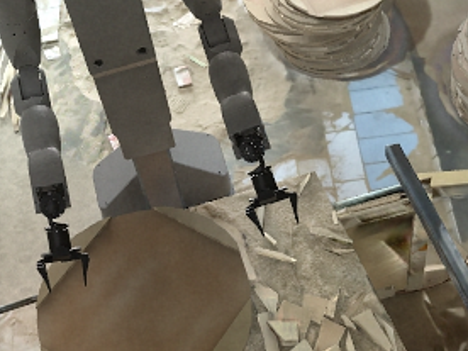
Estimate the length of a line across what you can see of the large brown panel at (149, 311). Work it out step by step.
Physical size: about 58.9 cm
Opposite edges: (37, 333), (250, 292)
Size in the image = sqrt((250 - 37)^2 + (333 - 292)^2) = 217 px
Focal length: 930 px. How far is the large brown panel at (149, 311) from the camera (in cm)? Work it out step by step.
Distance from the camera = focal length * physical size / size in the image = 930 * 58.9 / 217 = 252.4 cm
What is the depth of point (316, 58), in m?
3.875
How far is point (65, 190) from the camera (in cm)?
238.6
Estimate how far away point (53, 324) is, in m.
2.532
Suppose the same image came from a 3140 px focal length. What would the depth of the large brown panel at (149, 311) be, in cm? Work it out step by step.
Distance from the camera = focal length * physical size / size in the image = 3140 * 58.9 / 217 = 852.3 cm
